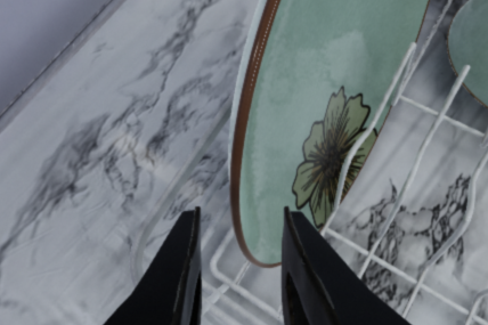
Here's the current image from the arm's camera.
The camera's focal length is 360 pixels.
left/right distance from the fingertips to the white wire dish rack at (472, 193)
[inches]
4.5 to the right
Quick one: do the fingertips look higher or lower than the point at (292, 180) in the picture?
lower
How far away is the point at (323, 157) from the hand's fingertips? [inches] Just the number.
5.8
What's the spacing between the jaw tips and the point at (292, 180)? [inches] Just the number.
4.4
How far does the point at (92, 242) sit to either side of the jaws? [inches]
3.9 to the left
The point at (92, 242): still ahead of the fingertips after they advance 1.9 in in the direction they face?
yes
